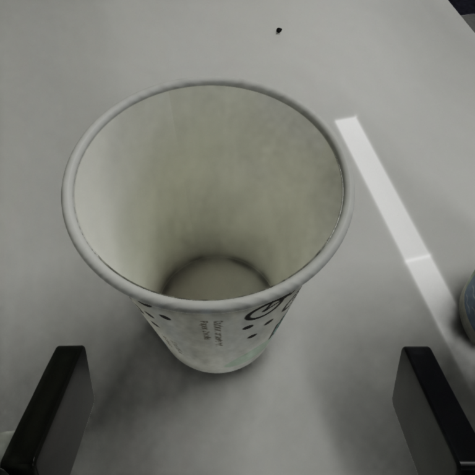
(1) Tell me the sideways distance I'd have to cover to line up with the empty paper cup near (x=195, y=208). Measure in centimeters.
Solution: left: 2.1
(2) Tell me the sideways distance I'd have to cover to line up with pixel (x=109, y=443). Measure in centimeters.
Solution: left: 5.8
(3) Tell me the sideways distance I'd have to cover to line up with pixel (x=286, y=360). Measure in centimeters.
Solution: right: 2.2
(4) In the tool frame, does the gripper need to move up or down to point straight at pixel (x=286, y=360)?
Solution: down
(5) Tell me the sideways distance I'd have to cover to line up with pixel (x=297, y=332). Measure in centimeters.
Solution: right: 2.9
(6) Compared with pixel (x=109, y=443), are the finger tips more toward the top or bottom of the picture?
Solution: top
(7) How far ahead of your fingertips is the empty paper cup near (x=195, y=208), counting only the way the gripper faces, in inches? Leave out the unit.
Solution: 3.5
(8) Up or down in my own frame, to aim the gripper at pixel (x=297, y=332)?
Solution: down
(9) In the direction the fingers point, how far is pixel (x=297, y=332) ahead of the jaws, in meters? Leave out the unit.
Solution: 0.078
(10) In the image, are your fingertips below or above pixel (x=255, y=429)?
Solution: above
